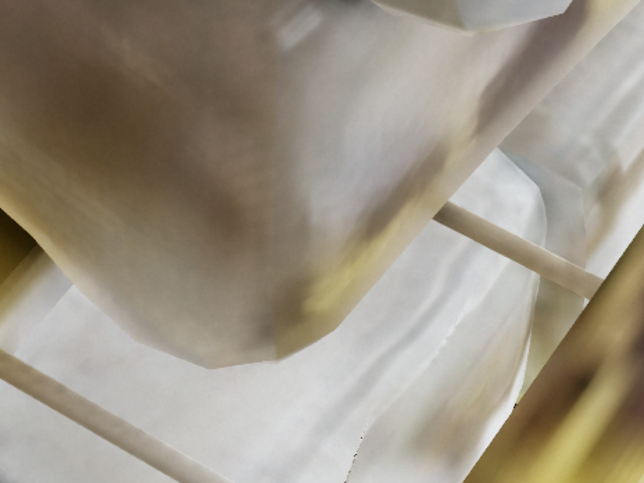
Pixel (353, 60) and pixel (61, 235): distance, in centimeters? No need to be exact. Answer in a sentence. Between pixel (353, 60) and pixel (61, 235), the distance is 5 cm.
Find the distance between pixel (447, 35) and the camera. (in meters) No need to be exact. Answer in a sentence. Seen from the camera, pixel (447, 35) lies at a depth of 0.25 m.
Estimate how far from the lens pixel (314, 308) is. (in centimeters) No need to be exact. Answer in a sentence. The camera sees pixel (314, 308) at a depth of 26 cm.
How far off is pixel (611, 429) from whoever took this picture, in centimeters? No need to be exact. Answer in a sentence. In camera coordinates, pixel (611, 429) has a depth of 26 cm.
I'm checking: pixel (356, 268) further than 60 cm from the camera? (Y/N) N
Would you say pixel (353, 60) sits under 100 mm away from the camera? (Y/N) N
